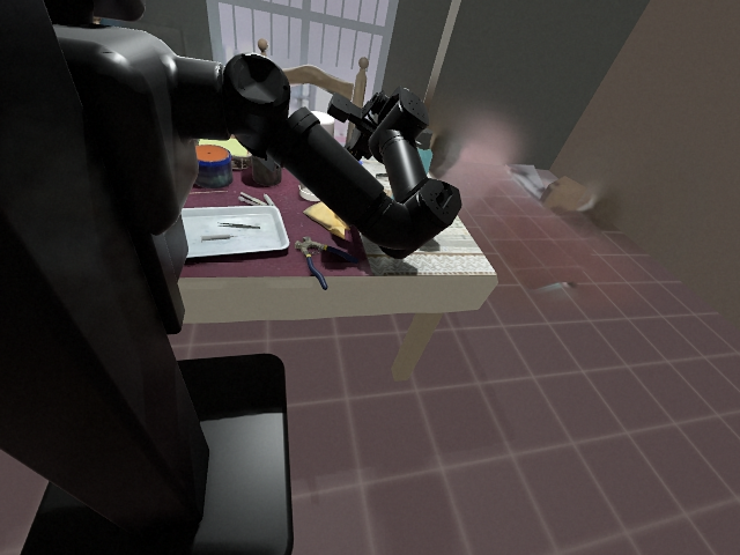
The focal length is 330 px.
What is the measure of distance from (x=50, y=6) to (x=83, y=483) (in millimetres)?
638

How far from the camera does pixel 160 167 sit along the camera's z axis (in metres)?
0.40

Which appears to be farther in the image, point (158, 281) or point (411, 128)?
point (411, 128)

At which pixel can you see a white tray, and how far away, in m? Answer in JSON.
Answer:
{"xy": [257, 215], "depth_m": 1.011}

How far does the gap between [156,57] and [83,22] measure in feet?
0.32

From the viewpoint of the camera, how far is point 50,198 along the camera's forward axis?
0.27 meters

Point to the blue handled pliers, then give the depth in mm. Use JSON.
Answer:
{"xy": [320, 248], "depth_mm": 950}

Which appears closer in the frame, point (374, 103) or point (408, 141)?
point (408, 141)

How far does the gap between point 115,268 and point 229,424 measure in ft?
2.51

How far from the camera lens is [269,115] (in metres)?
0.44

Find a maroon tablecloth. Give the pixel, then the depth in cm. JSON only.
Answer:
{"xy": [268, 271], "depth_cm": 86.0}

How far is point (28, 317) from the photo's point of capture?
267 mm

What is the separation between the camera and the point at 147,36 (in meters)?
0.42

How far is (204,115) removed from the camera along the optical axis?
0.44 m

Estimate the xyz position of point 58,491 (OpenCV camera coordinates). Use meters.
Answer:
(-0.753, 0.518, 0.800)

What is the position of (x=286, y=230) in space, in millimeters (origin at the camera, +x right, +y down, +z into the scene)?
(-251, -140, 994)

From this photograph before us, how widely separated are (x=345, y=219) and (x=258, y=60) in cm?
23.5

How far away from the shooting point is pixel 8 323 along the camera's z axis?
0.27m

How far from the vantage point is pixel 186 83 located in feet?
1.37

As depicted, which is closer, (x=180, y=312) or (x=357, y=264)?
(x=180, y=312)
